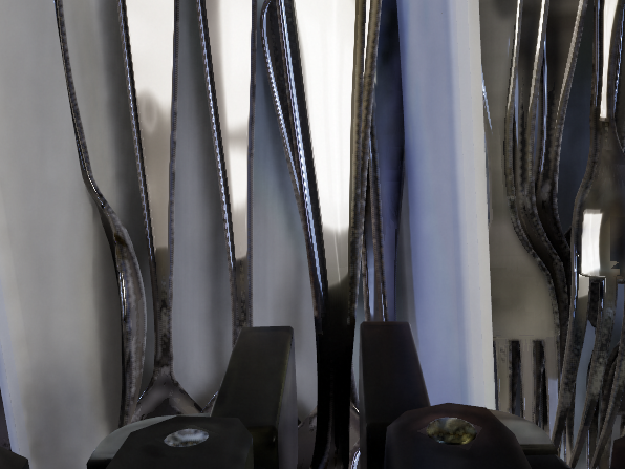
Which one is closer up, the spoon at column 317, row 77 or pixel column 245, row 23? the spoon at column 317, row 77
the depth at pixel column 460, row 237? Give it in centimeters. 16.0 centimeters
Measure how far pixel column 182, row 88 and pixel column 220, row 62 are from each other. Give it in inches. 0.5 inches
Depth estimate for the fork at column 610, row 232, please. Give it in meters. 0.181 meters
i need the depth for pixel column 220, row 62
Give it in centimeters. 19.6 centimeters
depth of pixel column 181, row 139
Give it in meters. 0.206 meters
